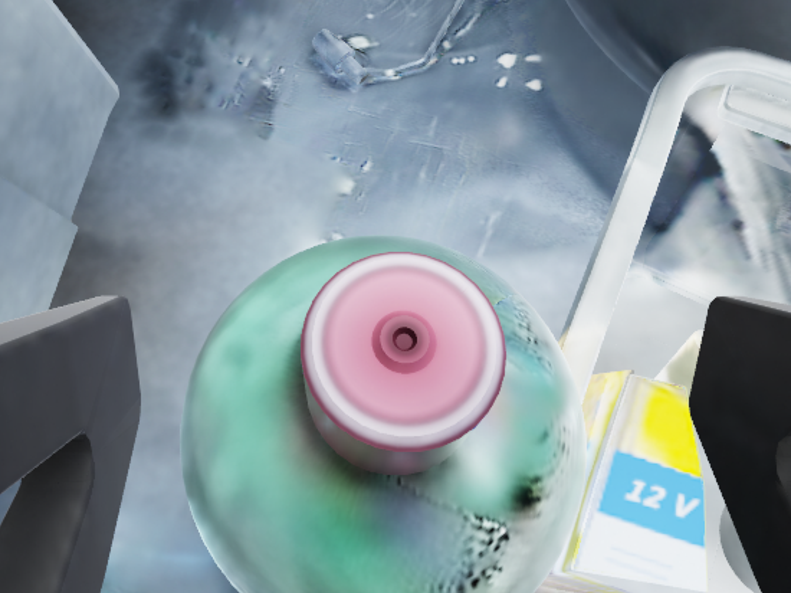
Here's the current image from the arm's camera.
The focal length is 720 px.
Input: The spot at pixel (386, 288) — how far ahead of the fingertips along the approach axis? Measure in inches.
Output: About 0.7 inches.
